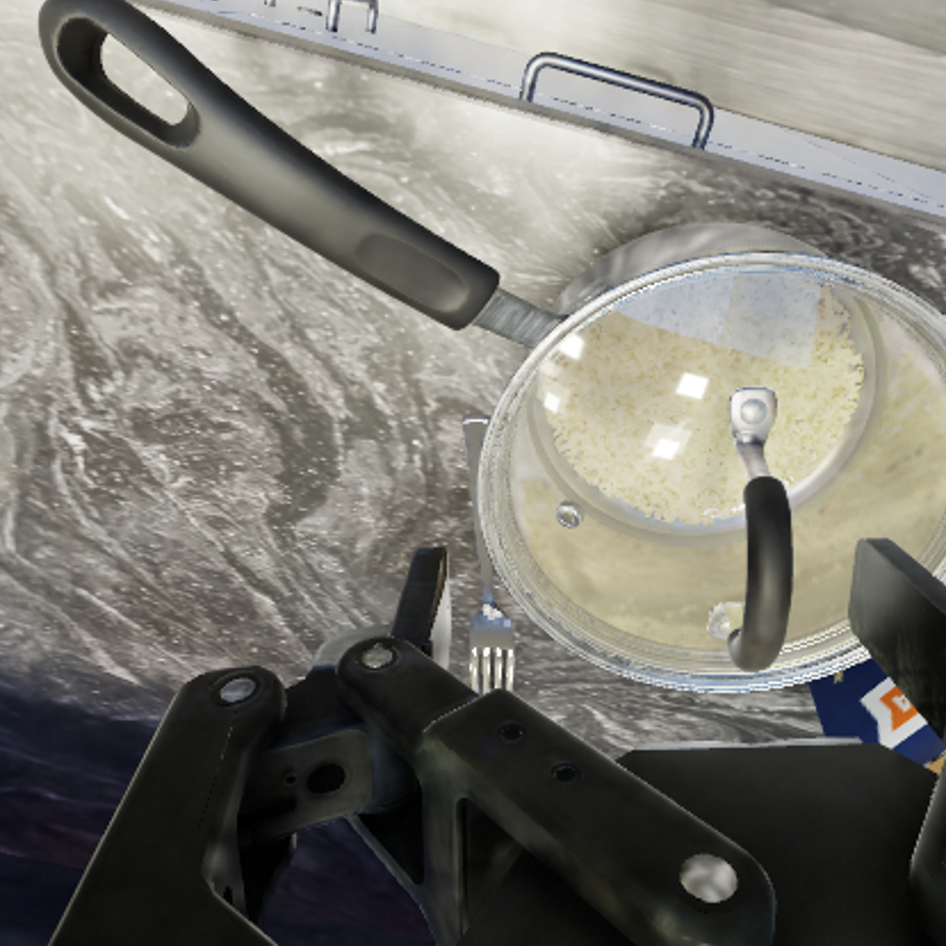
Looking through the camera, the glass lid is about 0.231 m away.
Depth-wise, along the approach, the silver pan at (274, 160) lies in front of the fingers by 0.045 m.
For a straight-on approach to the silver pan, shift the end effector 0.089 m left and 0.089 m up.
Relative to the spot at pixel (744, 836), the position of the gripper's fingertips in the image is higher.
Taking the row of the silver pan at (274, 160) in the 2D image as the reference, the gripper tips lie below it.
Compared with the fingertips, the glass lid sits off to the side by 0.041 m right.
